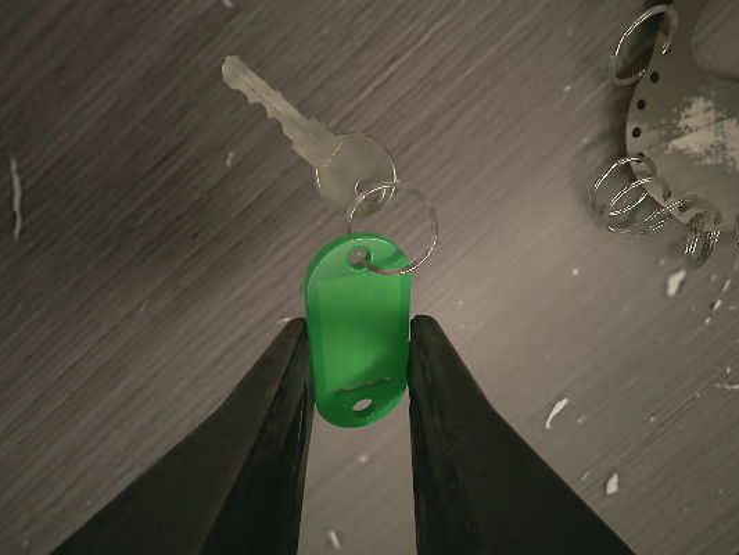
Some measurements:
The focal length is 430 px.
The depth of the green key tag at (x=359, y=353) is 9 cm.
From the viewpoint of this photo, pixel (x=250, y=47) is 13 cm away.
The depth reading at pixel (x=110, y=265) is 14 cm.
